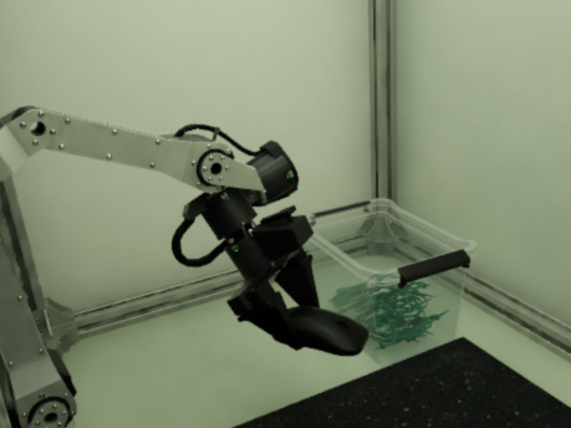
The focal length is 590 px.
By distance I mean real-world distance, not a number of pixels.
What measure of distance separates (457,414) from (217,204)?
0.426m

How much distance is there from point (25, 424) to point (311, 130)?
75.8 cm

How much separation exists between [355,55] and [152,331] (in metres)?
0.655

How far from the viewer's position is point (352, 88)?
1189 mm

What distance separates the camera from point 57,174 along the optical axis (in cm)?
98.6

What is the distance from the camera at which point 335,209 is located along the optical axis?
105.1 centimetres

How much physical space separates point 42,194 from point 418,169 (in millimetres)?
701

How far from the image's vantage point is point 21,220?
94.0 cm

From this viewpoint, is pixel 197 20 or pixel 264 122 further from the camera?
pixel 264 122

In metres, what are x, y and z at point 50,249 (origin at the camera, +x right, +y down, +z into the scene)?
(-0.406, 0.061, 1.016)

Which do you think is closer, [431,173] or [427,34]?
[427,34]

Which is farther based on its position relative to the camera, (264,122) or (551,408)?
(264,122)

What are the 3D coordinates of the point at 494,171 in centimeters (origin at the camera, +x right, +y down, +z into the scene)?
(35.1, -7.2, 99.3)

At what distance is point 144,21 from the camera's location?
0.976m

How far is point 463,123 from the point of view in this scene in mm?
1036

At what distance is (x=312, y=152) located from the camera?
119.2 centimetres

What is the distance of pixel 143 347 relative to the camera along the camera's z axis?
100.7cm
